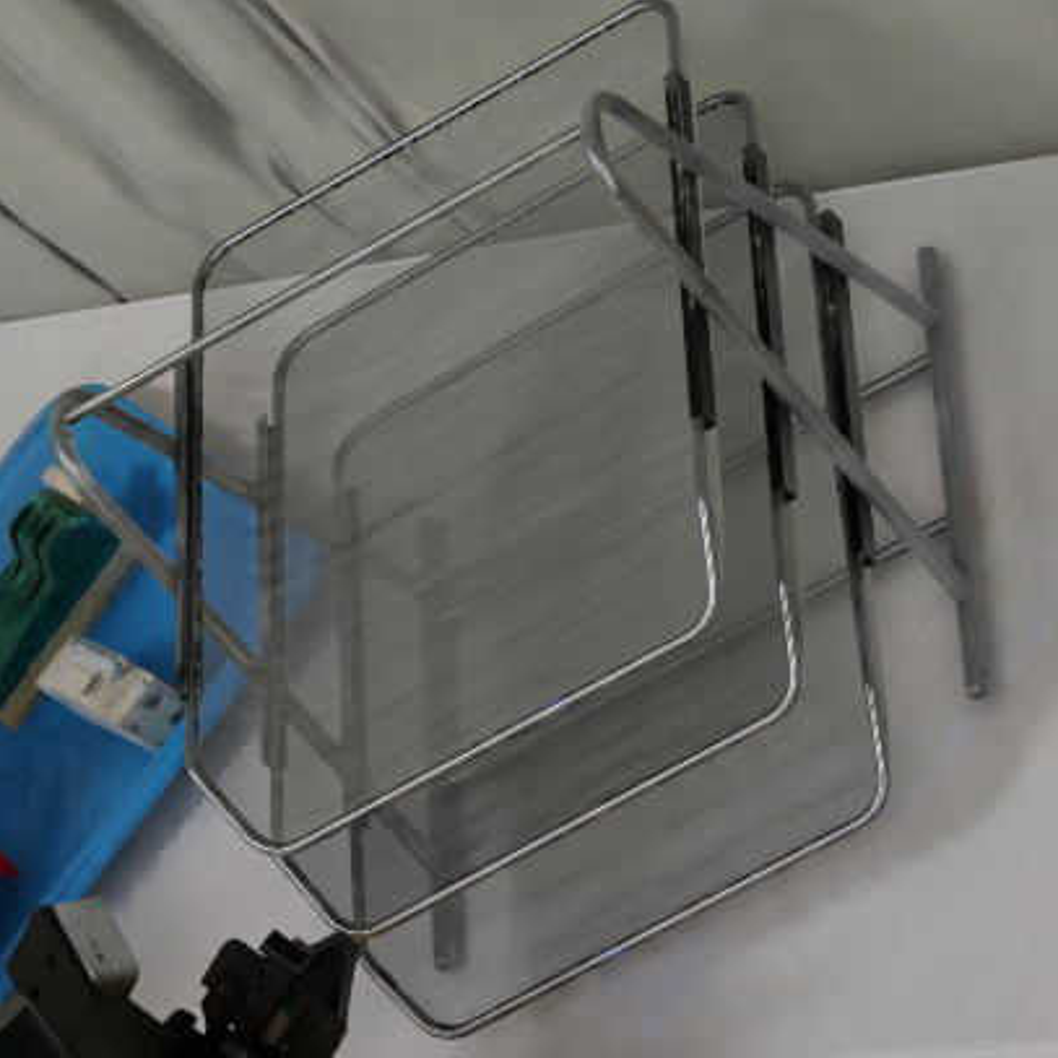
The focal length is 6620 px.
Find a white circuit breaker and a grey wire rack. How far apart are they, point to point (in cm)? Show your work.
White circuit breaker: at (87, 677), depth ≈ 301.1 cm
Grey wire rack: at (614, 321), depth ≈ 277.9 cm
Gap in the image plane ≈ 29.8 cm
Depth gap = 301.1 − 277.9 = 23.2 cm
Straight-line distance = √(gap in the image plane² + depth gap²) = √(29.8² + 23.2²) = 37.8 cm
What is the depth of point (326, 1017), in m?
2.616
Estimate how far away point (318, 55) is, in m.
3.026
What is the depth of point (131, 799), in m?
2.993
